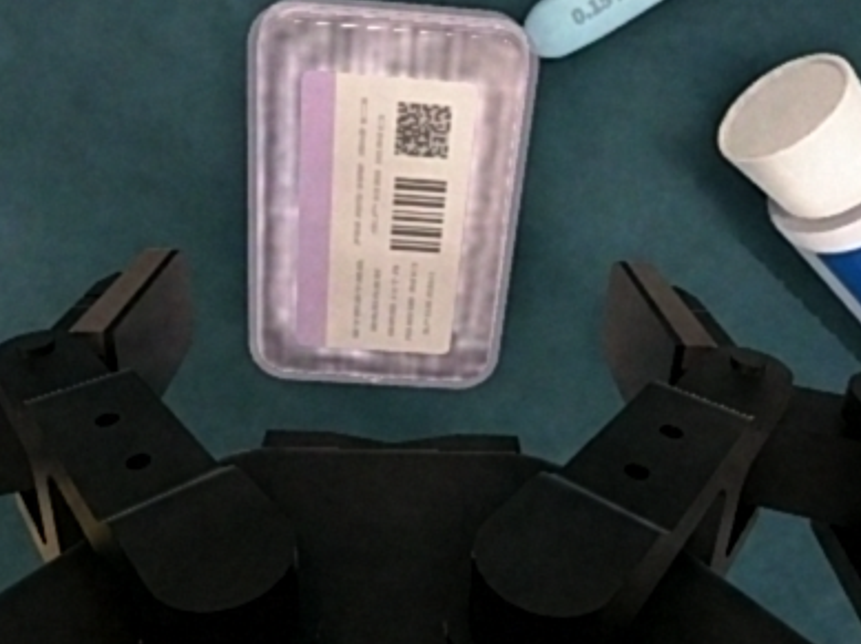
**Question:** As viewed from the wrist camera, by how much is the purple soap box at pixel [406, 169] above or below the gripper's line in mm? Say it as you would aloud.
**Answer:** up: twenty millimetres

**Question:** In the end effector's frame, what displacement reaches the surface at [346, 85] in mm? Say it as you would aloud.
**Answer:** left: twelve millimetres / up: thirty-nine millimetres / forward: twenty-one millimetres

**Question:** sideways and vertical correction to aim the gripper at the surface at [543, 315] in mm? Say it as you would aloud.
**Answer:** right: forty millimetres / down: thirty-two millimetres

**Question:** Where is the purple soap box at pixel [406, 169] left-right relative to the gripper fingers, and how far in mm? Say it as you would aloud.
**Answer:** right: one millimetre

